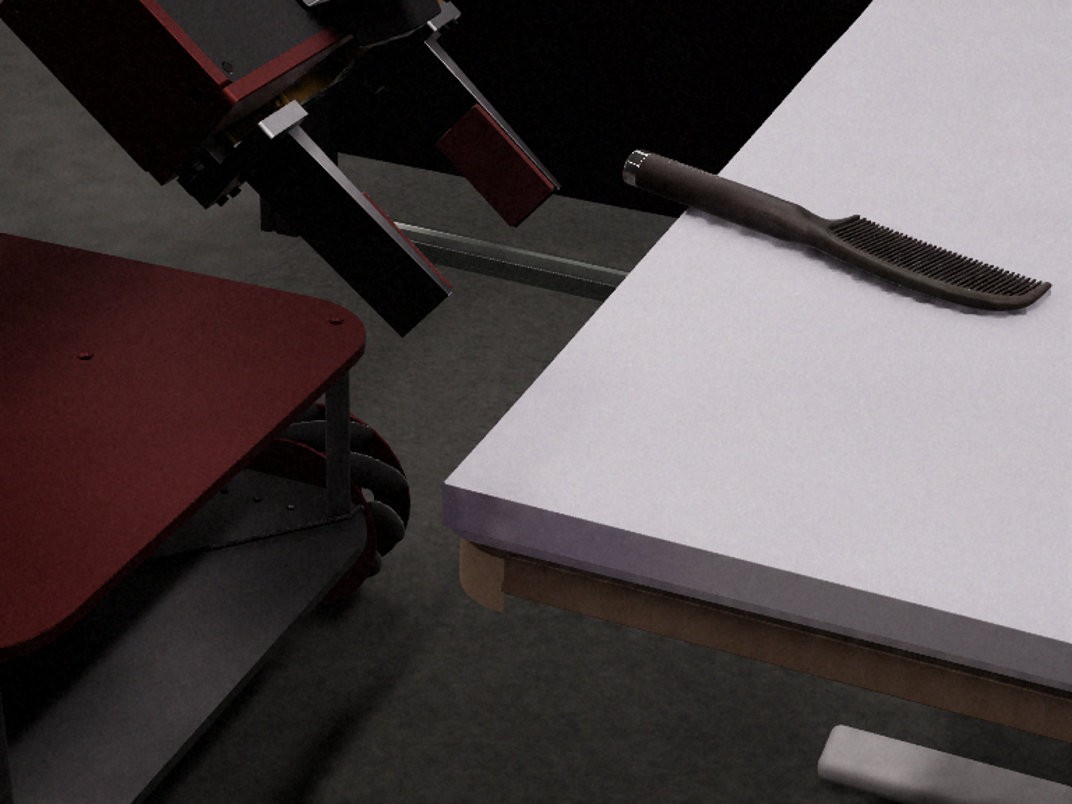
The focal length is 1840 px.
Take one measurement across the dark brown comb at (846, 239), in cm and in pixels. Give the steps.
Physical span ≈ 21.5 cm
Edge pixels: (625, 161), (1031, 304)
Apparent span = sqrt((1031 - 625)^2 + (304 - 161)^2) = 430 px
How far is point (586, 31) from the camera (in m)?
2.24
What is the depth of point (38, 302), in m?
1.48
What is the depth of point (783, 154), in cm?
99.3
